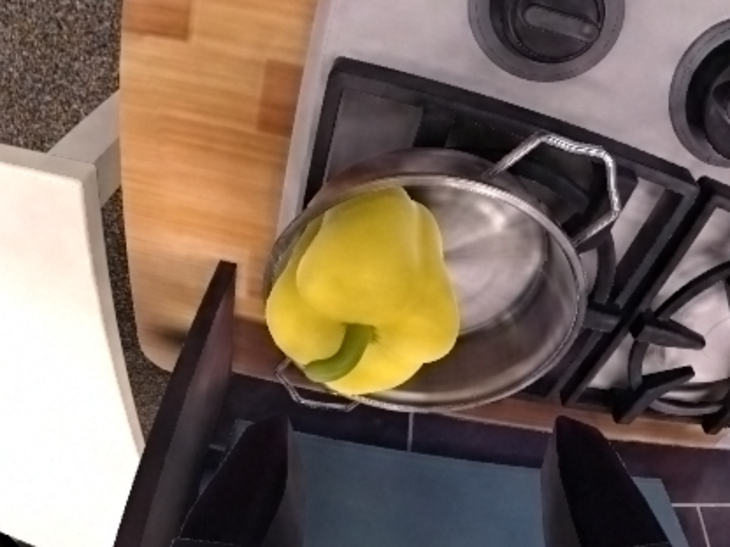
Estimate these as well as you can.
- Horizontal alignment with the yellow fruit requires moving which way, left or right?
- left
- How much more forward travel do the fingers need to be level with the yellow fruit?
- roughly 2.6 cm
- From the fingertips, how far forward (along the gripper axis) is the spot at pixel (618,20)?
- roughly 8.6 cm
- Is the spot at pixel (618,20) on the left or right of the gripper as seen in the photo?
- right
- Determine whether the spot at pixel (537,312) is within 13 cm of the end-effector fingertips. (Y/N)
- Y
